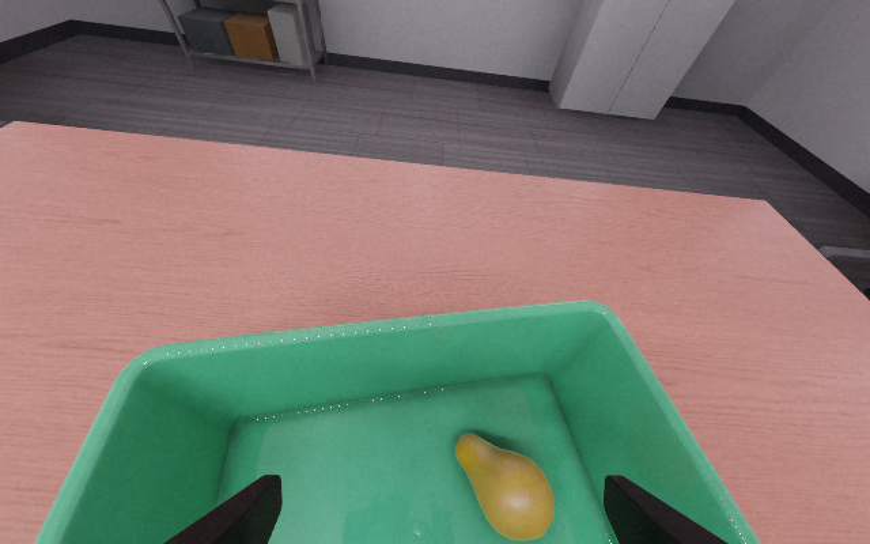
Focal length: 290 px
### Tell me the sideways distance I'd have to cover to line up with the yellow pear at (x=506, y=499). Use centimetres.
5.5 cm right

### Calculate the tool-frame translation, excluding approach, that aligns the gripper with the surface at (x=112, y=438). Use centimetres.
20.7 cm left; 5.5 cm down

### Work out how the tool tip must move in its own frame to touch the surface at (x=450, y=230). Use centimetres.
2.5 cm right; 9.4 cm up; 43.9 cm forward

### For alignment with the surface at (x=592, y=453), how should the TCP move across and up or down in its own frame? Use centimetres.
15.6 cm right; 14.1 cm down

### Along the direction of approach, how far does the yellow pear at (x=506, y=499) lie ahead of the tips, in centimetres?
14.5 cm

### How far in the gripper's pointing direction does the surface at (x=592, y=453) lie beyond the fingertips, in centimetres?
20.3 cm

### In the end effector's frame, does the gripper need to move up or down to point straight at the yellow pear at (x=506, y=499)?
down

